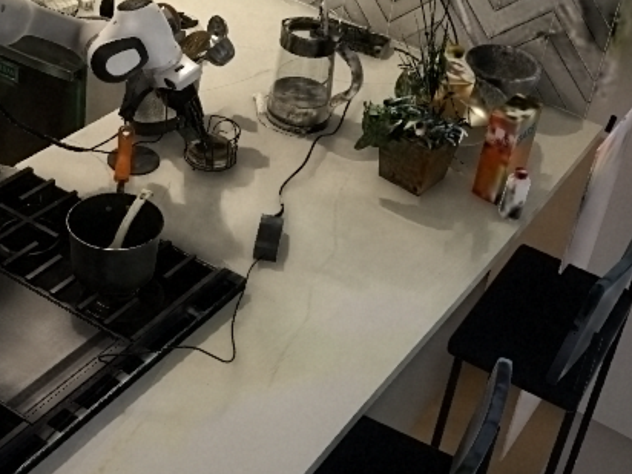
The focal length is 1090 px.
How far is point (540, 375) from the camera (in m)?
2.355
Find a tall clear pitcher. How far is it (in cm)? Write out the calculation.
Position in the image: (302, 40)
Edges: (280, 24), (329, 114)
Span in pixels = sqrt((329 - 280)^2 + (114 - 24)^2) = 102 px
Actual span ≈ 24.3 cm
Depth = focal length * actual span / span in pixels = 1090 * 24.3 / 102 = 259.7 cm
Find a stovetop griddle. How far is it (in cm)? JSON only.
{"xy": [8, 345], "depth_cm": 180.7}
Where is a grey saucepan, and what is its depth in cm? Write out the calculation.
Position in the image: (89, 230)
Edges: (67, 216), (156, 205)
Span in pixels = sqrt((156 - 67)^2 + (216 - 205)^2) = 90 px
Actual span ≈ 15.8 cm
Depth = focal length * actual span / span in pixels = 1090 * 15.8 / 90 = 191.4 cm
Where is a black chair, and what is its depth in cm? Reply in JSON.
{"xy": [580, 336], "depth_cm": 222.2}
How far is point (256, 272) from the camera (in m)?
2.109
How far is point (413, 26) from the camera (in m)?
3.012
